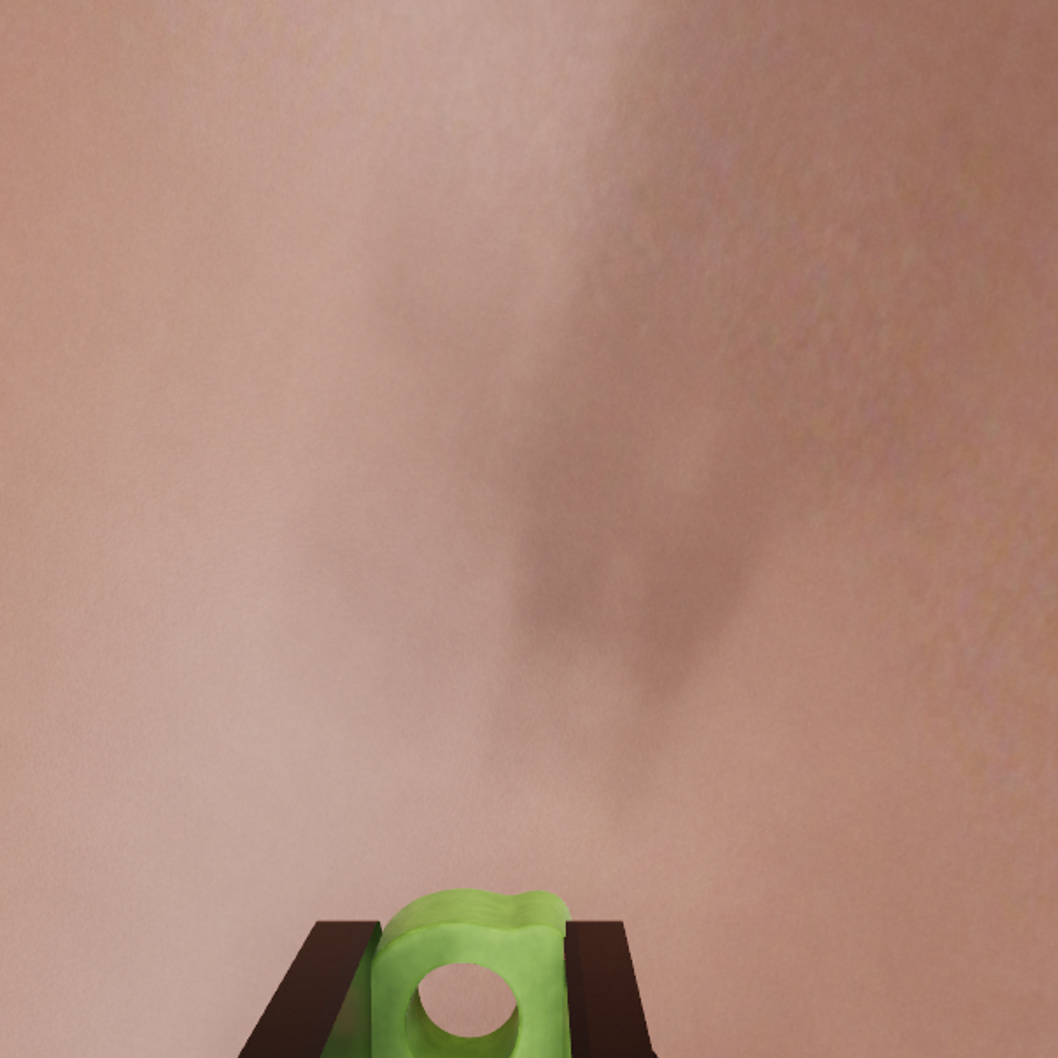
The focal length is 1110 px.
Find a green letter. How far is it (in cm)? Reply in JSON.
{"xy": [526, 948], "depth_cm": 11.5}
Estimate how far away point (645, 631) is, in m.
0.197
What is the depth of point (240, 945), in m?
0.202
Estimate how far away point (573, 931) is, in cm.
11.7
